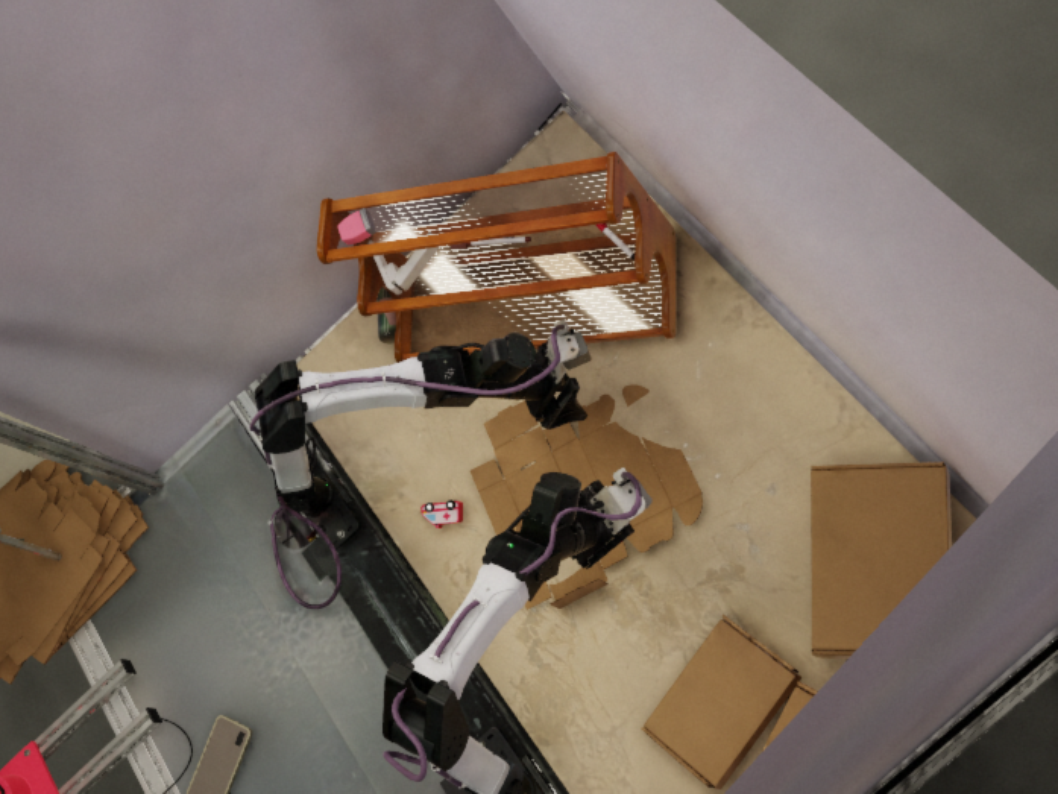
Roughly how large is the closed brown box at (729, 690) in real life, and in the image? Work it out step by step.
Real span: about 20.5 cm
Opposite edges: (678, 762), (763, 644)
Apparent span = sqrt((763 - 678)^2 + (762 - 644)^2) = 145 px
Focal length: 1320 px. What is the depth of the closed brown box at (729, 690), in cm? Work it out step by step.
Depth = focal length * real span / apparent span = 1320 * 20.5 / 145 = 186.6 cm
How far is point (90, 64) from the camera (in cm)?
179.3
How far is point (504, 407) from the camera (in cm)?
220.1
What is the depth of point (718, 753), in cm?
185.0
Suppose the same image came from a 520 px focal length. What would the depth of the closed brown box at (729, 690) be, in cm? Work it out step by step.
Depth = focal length * real span / apparent span = 520 * 20.5 / 145 = 73.5 cm
